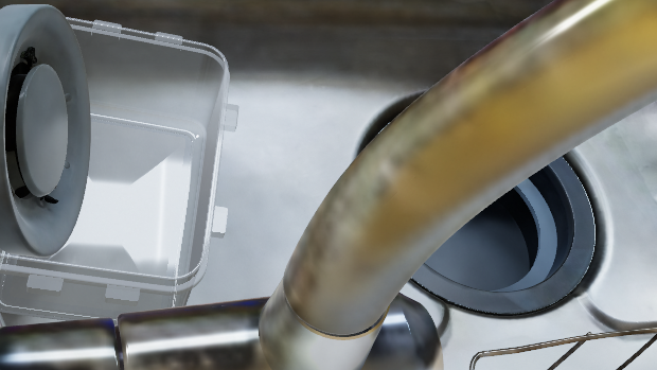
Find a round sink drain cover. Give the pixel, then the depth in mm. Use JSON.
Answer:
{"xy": [32, 102], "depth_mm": 521}

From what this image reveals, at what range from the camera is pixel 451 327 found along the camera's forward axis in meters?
0.635

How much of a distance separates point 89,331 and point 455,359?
0.378 metres

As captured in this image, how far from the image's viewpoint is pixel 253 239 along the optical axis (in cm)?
63.3

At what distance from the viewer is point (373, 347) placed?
0.294m

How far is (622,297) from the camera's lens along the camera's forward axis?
67.3 cm

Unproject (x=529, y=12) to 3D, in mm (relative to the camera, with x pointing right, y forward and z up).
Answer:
(173, 797, 149)

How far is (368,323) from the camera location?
263 millimetres

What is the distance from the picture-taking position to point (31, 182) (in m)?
0.526

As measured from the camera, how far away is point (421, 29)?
2.515 ft

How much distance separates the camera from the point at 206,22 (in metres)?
0.719

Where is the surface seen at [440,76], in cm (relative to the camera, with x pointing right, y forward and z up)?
(9.0, 75.4, 8.7)
